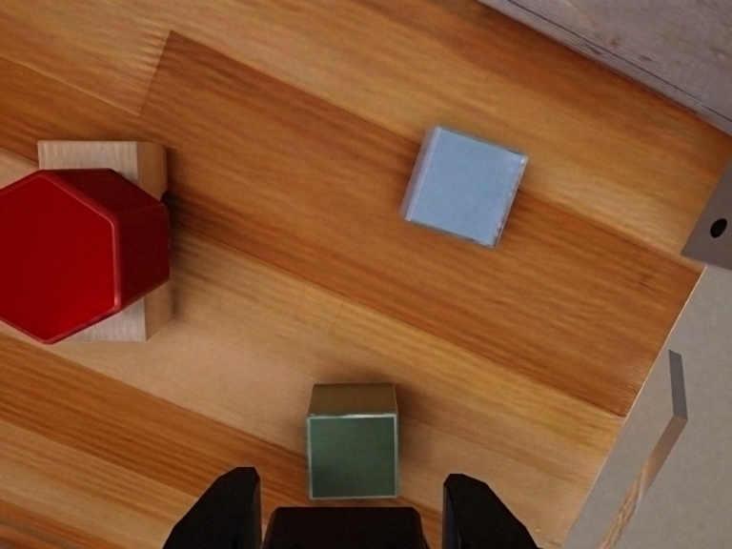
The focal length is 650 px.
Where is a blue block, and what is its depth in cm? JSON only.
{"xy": [464, 167], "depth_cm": 19.2}
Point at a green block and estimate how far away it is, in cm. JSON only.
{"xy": [335, 418], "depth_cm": 20.5}
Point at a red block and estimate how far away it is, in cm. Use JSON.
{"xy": [68, 255], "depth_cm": 15.3}
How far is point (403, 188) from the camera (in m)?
0.222
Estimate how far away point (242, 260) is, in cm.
22.6
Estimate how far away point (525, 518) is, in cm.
24.4
